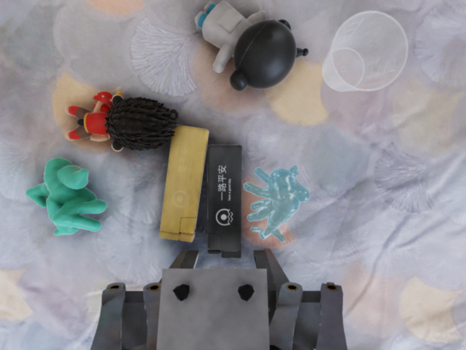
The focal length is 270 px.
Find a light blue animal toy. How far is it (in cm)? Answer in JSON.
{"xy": [290, 189], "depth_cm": 17.5}
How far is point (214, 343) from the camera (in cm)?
6.5
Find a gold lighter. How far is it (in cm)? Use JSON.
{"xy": [185, 203], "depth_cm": 18.9}
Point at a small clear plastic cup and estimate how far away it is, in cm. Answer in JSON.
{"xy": [376, 44], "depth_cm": 17.1}
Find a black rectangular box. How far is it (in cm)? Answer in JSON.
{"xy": [229, 242], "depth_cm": 19.2}
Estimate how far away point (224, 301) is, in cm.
6.8
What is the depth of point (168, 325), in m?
0.07
